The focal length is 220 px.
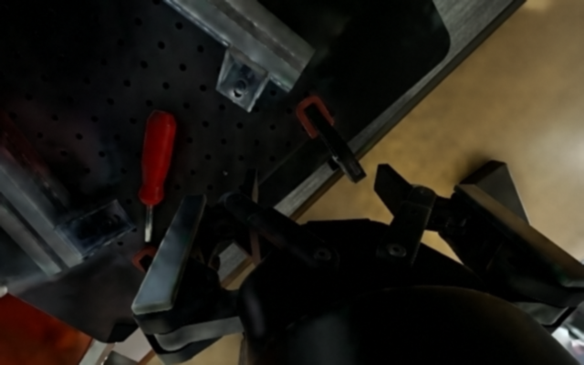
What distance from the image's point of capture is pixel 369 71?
0.832 feet

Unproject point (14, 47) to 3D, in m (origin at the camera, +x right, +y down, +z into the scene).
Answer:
(-0.251, -0.122, 0.201)

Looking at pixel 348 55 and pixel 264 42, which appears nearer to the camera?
pixel 264 42

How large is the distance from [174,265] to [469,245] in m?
0.14

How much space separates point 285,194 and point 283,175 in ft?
0.08

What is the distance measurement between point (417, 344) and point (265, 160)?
234 mm

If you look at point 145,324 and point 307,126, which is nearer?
point 145,324

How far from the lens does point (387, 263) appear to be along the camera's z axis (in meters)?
0.07

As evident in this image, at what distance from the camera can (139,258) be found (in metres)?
0.27

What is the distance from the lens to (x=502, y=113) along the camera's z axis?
0.30 m

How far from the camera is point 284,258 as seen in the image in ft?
0.27

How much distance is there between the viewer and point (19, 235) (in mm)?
210

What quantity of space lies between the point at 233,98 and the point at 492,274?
231mm

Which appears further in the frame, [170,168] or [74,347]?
[74,347]

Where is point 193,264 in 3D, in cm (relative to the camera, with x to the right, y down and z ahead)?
(-3.4, 2.8, 7.7)

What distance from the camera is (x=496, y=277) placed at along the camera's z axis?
7.8 cm

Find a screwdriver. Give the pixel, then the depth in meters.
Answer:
(161, 149), 0.218 meters

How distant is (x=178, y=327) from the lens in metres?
0.07
